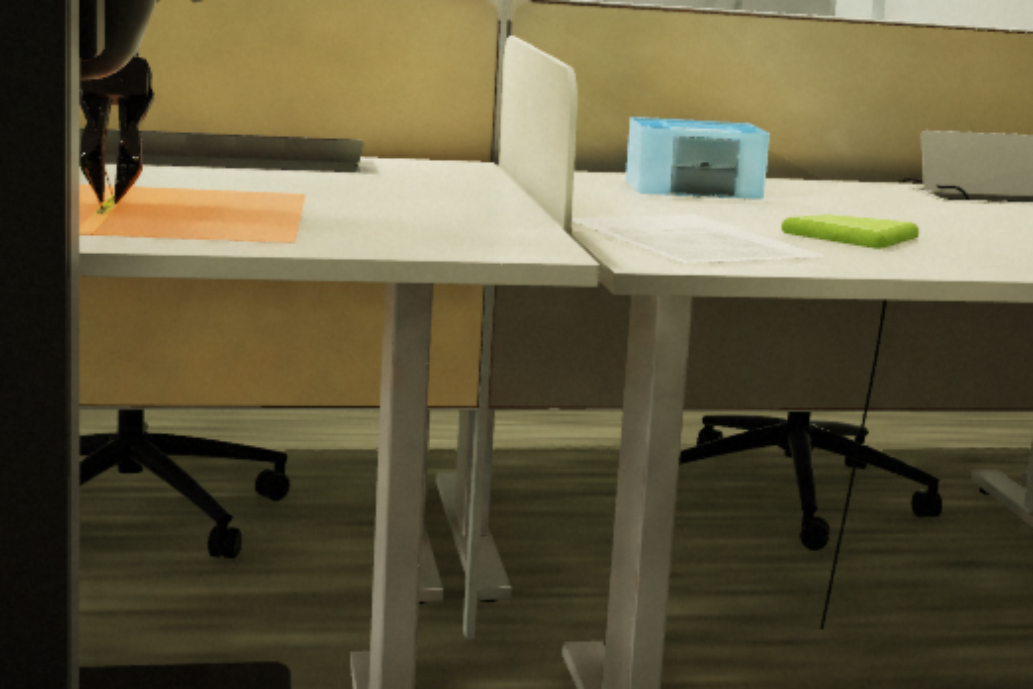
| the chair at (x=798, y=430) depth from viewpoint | 3.48 m |
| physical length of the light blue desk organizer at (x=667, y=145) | 0.22 m |
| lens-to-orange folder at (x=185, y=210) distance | 1.88 m |
